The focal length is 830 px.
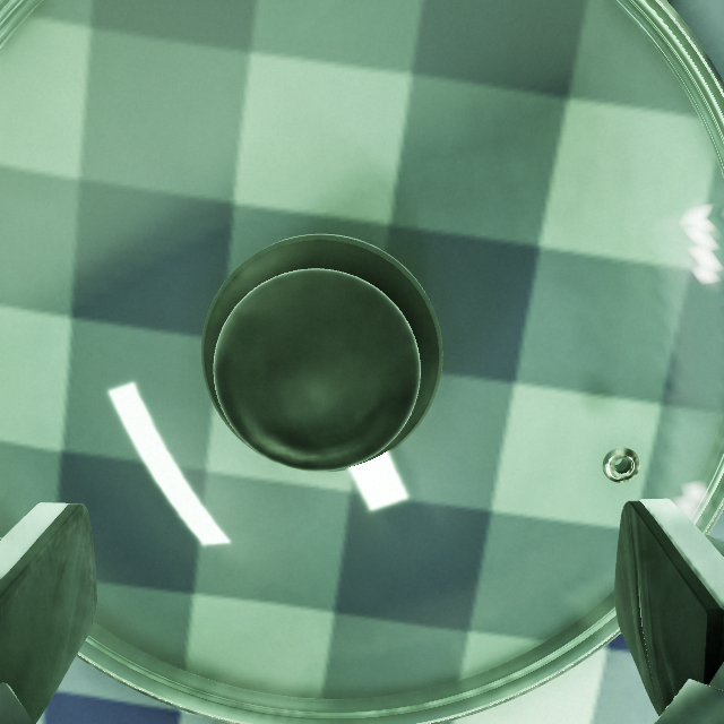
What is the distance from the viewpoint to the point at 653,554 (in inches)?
4.60

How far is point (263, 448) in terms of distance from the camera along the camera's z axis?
19.3 centimetres

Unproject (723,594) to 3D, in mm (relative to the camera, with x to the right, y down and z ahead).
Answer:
(43, 28, 99)

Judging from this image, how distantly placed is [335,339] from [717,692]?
0.385ft

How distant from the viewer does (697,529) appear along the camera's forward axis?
0.117 metres

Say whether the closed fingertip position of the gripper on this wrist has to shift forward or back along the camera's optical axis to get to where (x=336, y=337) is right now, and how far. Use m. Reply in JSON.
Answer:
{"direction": "forward", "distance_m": 0.032}

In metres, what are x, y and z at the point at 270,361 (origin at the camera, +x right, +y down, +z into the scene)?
(-0.020, 0.000, 0.181)

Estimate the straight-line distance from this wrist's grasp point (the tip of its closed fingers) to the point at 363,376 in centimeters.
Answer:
4.2

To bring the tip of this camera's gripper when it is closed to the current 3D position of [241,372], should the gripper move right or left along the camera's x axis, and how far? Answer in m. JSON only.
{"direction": "left", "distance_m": 0.025}

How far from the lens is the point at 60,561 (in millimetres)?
120

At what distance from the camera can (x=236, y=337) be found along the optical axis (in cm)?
18.6

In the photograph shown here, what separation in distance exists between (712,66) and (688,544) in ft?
0.484

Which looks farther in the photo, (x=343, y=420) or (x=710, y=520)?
(x=710, y=520)

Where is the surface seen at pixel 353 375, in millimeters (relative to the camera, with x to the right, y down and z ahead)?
(-2, 3, 180)

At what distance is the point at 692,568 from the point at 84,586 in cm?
9.0

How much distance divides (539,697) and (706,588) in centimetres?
18.1

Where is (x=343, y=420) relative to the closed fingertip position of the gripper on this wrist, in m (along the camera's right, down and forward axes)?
(-0.003, -0.015, 0.035)

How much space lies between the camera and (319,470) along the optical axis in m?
0.195

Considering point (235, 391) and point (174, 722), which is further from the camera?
point (174, 722)

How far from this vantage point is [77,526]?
0.417ft

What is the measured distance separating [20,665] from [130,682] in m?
0.158

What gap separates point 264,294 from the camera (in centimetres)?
18.5

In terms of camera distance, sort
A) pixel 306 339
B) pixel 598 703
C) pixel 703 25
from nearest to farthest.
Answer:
pixel 306 339 → pixel 703 25 → pixel 598 703

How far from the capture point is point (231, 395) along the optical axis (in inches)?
7.45

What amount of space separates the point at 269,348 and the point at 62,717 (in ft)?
0.541

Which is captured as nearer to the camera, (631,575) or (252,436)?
(631,575)

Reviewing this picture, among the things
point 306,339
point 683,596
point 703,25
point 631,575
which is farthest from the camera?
point 703,25
